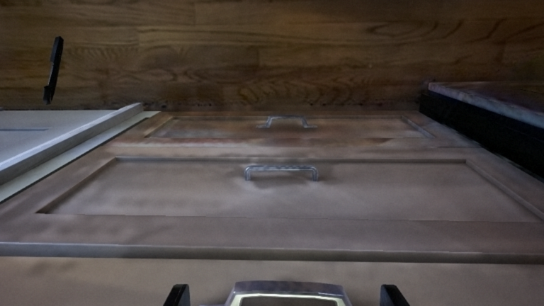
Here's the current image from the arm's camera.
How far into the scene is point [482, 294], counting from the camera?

9.7 inches

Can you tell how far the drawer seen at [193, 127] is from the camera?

29.4 inches

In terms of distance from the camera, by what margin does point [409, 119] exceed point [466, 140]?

6.2 inches

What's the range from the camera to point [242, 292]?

8.4 inches

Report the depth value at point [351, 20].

35.5 inches

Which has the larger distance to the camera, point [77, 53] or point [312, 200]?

point [77, 53]

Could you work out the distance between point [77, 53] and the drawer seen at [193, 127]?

19.7 inches

